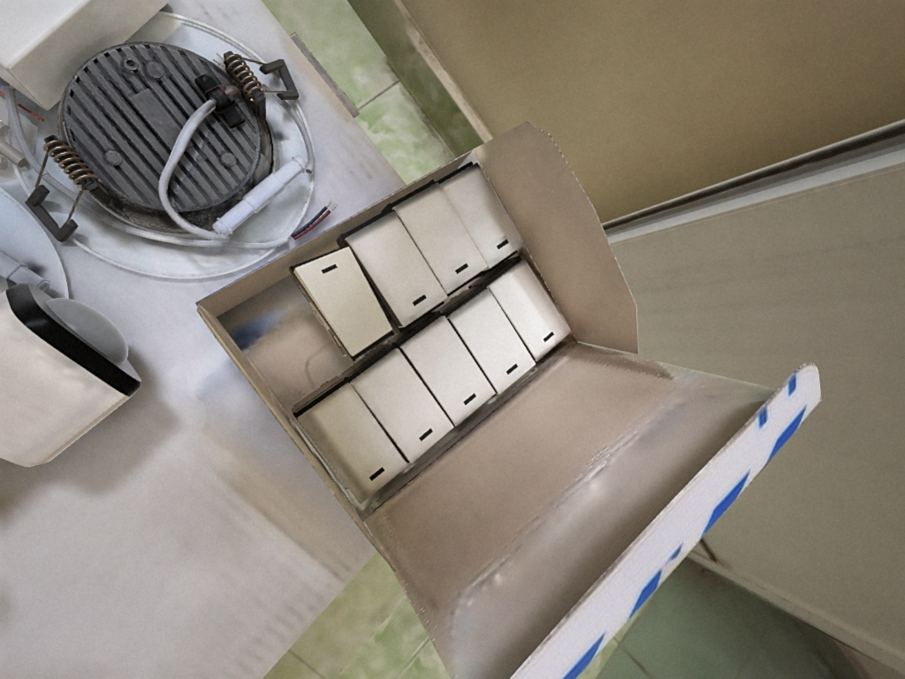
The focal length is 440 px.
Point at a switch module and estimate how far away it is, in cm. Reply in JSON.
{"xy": [436, 209], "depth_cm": 17.4}
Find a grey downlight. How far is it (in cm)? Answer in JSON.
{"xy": [203, 125], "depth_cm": 18.6}
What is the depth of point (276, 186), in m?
0.198
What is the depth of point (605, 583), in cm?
8.3
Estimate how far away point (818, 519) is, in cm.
58.3
